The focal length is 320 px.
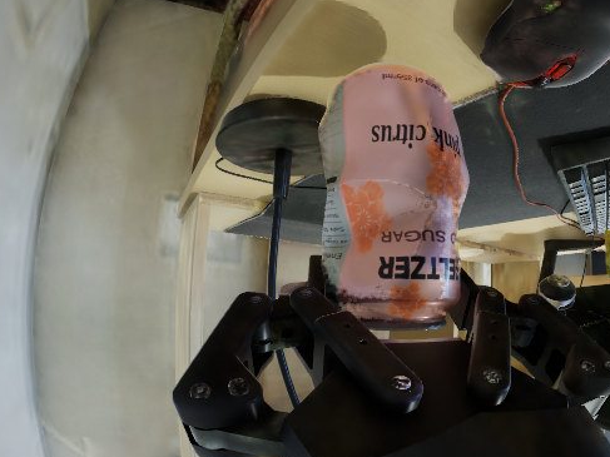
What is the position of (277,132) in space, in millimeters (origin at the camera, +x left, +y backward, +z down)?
(21, -239, -73)

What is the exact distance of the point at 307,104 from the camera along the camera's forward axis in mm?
224

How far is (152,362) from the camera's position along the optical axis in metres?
0.63

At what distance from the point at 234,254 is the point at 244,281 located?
0.07 meters

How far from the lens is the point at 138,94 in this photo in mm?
692

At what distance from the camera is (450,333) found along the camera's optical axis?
2.305 ft

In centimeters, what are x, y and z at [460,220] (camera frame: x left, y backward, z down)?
(-28.6, -55.0, -1.6)

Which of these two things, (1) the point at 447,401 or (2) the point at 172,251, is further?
(2) the point at 172,251

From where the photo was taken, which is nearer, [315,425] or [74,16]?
[315,425]

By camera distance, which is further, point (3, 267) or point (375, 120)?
point (3, 267)

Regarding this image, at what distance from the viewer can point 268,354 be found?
0.12 meters

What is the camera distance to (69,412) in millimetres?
512

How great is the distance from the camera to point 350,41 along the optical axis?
0.534 feet

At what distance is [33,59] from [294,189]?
0.50m

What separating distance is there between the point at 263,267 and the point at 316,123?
606mm

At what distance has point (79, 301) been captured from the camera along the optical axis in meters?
0.58

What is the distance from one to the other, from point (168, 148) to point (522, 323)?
30.51 inches
